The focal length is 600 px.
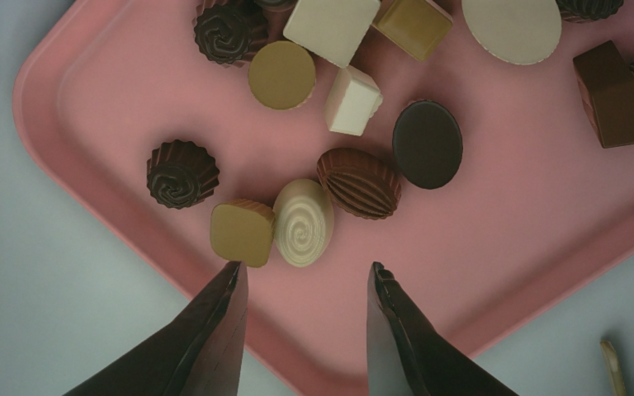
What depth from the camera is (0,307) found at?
29.4cm

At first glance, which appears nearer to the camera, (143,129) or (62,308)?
(143,129)

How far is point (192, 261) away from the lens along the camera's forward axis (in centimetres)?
27.0

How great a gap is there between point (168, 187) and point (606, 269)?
0.184 m

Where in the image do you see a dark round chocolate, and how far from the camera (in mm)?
(182, 187), 239 mm

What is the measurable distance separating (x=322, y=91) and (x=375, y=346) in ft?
0.447

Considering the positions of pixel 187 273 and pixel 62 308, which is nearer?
pixel 187 273

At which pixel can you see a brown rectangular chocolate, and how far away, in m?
[607,82], 0.214 m

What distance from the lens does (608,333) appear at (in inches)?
11.16

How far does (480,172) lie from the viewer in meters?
0.250

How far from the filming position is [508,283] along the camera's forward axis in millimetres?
270

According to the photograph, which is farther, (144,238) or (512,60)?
(144,238)

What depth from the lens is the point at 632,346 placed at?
0.937 ft

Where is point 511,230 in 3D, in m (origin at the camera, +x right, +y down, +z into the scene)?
(0.085, 0.014, 0.260)

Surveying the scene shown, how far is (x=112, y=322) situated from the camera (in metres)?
0.295

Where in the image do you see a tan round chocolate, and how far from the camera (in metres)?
(272,74), 0.222 metres

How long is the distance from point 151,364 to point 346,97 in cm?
14.5

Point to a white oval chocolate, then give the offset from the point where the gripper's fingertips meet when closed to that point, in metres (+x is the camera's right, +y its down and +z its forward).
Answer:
(315, 223), offset (0.000, -0.002, 0.110)

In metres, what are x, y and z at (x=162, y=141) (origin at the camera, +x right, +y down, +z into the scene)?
(-0.065, -0.024, 0.251)

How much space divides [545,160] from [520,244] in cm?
4.0

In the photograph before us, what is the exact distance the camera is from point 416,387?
3.31 inches
